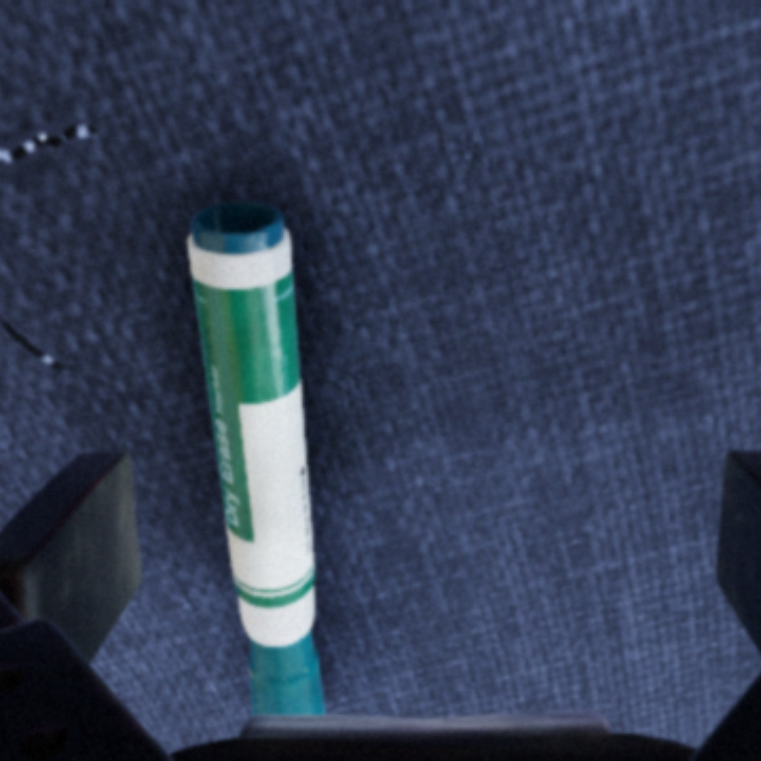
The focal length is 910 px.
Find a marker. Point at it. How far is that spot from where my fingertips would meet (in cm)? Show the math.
Where the fingertips would meet: pixel (429, 481), depth ≈ 14.8 cm
Marker: pixel (256, 267), depth ≈ 15.2 cm
Ahead = object depth - fingertip depth = 15.2 - 14.8 = 0.4 cm
Right of the fingertips ≈ -2.9 cm
Down from the fingertips ≈ -3.5 cm
Total distance = √(ahead² + right² + down²) = √(0.4² + (-2.9)² + (-3.5)²) = 4.6 cm
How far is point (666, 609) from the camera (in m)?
0.22
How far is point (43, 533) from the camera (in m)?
0.10
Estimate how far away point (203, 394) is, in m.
0.19
